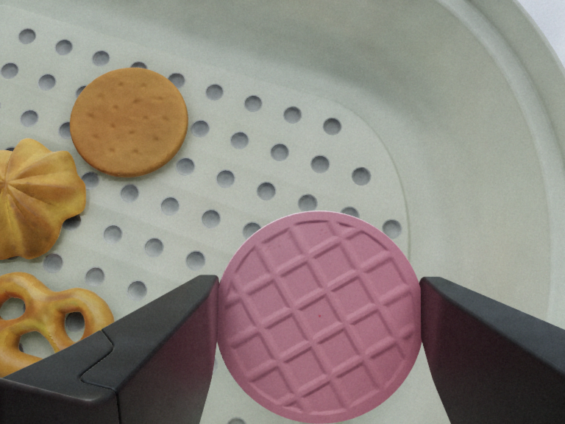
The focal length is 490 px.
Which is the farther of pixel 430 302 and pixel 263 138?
pixel 263 138

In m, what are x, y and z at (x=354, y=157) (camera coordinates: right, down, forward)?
(0.027, -0.020, 0.185)

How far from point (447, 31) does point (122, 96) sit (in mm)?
119

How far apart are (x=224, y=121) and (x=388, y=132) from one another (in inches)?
2.51

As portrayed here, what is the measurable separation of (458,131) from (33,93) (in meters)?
0.161

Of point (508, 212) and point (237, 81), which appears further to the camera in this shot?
point (237, 81)

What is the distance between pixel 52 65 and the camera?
0.635 feet

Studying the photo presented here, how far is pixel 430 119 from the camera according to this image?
185 millimetres

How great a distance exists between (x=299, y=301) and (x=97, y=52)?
146mm

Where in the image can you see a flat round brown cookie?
(142, 140)

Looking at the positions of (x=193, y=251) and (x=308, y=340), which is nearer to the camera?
(x=308, y=340)

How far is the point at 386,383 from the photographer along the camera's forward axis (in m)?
0.102

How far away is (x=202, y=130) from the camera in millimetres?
189

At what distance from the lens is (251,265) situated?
10.4 centimetres

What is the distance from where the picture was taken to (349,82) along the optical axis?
194mm

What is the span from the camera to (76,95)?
0.626 feet

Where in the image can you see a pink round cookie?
(291, 306)

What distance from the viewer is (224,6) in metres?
0.192

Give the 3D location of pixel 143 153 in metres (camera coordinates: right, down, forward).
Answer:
(-0.051, -0.021, 0.179)
